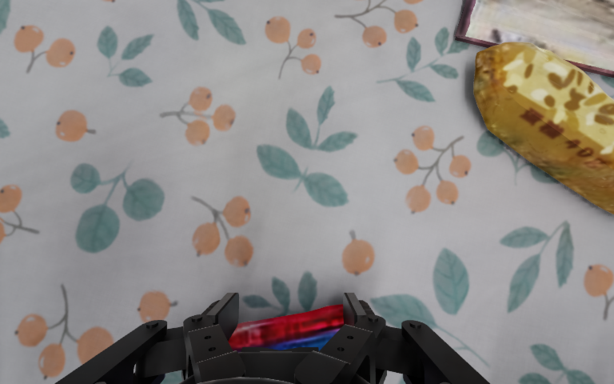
**Between pixel (157, 345) and pixel (62, 221), which is nearer the lens?**
For pixel (62, 221) versus pixel (157, 345), closer to the camera is pixel (157, 345).

**dist pixel (62, 221) to the golden snack packet at (522, 74)?**
The golden snack packet at (522, 74) lies at a distance from pixel (62, 221) of about 0.357 meters.

**So how far away from us is pixel (177, 31) in this picture?**
Pixel (177, 31) has a depth from the camera of 0.195 meters.

**Q: distance between pixel (588, 57) and pixel (157, 345)?**
From pixel (588, 57) to pixel (157, 345) it is 0.350 meters.

**Along the viewing direction, how far away is the golden snack packet at (522, 74)?**
From the lens, the golden snack packet at (522, 74) is about 0.172 meters away.

**Say the depth of pixel (588, 57).**
The z-distance from the camera to pixel (588, 57) is 0.189 meters.

**Depth to pixel (265, 87), please.**
The photo places pixel (265, 87) at a depth of 0.192 meters.

**Depth to pixel (503, 245), please.**
In camera coordinates, pixel (503, 245) has a depth of 0.183 meters.

